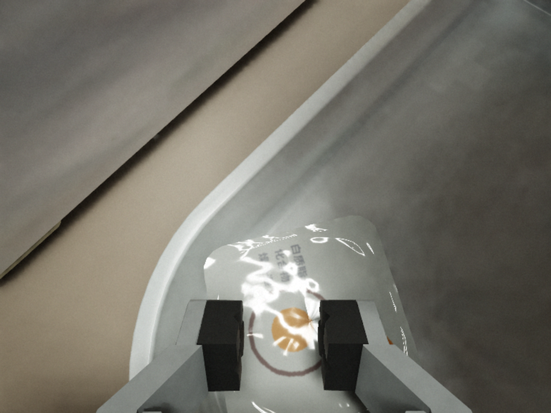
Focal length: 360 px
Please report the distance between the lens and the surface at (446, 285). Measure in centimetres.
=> 18.2 centimeters.
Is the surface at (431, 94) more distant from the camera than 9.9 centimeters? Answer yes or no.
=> Yes.
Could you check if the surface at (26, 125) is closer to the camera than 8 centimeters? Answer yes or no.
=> No.
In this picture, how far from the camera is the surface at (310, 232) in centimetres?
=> 13.1 centimeters.
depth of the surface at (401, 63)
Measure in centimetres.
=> 20.0 centimeters.
